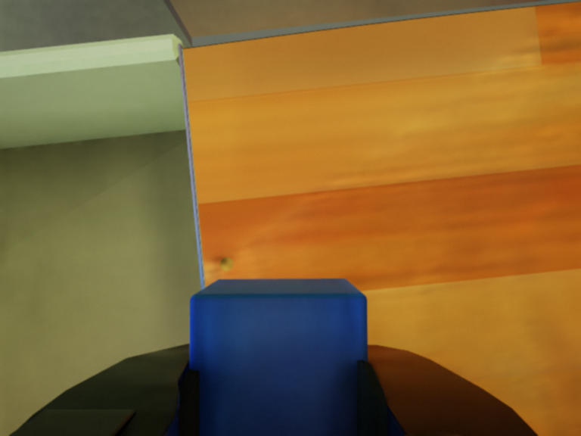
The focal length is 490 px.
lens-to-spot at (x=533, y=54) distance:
5.7in
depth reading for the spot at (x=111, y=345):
9.2in
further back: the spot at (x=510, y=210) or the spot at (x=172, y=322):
The spot at (x=172, y=322)
